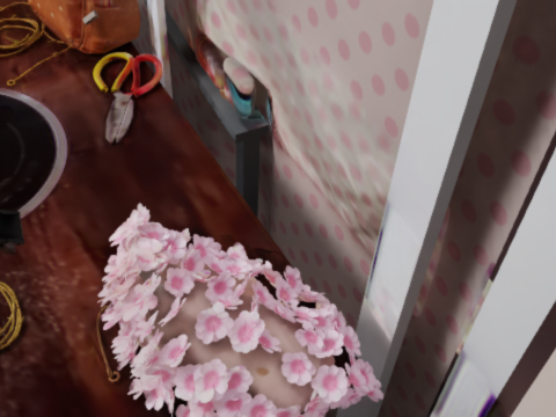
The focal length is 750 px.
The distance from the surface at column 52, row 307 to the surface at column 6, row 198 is 7.8 inches.
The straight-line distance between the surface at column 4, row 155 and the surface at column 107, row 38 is 10.4 inches.
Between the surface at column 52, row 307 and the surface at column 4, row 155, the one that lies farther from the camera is the surface at column 4, row 155.
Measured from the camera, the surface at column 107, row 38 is 48.4 inches away.
